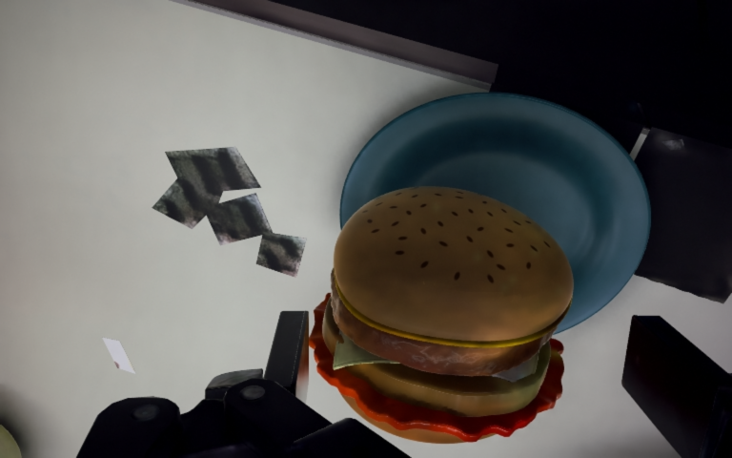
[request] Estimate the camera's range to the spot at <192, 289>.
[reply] 10.6 inches
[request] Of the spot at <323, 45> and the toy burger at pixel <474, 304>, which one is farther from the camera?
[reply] the spot at <323, 45>
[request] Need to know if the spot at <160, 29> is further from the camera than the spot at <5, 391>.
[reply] no
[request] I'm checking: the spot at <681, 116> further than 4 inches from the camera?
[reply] yes
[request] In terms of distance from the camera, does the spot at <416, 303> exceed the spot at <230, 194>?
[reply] no
